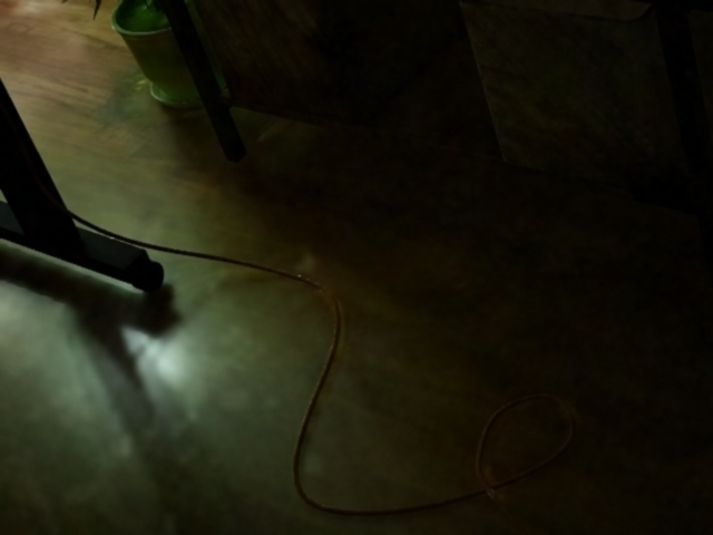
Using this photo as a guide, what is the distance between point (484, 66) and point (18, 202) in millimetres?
719

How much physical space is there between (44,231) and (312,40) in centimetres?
47.3

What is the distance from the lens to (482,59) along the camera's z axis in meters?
2.00

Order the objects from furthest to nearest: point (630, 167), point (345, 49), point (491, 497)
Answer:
point (345, 49) > point (630, 167) > point (491, 497)

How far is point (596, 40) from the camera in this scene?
1.85 meters

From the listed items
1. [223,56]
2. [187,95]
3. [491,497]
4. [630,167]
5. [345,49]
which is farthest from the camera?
[187,95]

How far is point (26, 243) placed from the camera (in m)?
2.41

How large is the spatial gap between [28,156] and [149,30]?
1.559 feet

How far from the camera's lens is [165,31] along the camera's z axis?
8.424ft

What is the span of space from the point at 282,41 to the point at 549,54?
1.595 feet

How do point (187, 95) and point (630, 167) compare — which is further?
point (187, 95)

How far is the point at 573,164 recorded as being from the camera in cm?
201.9

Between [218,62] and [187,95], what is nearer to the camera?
[218,62]

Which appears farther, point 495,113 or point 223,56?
point 223,56

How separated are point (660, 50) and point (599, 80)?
0.273 ft

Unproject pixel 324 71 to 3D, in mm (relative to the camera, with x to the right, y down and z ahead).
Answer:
(-44, -274, 2247)

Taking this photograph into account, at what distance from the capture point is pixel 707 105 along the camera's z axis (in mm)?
1961

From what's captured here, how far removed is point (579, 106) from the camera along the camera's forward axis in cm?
194.2

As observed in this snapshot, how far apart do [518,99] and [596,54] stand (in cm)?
16.0

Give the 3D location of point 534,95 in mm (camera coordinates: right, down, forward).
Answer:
(219, -212, 1979)

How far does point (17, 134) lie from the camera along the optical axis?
218.9 cm

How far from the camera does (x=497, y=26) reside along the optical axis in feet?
6.36

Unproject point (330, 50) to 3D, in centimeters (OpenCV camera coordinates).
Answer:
(-3.6, -29.8, 220.7)
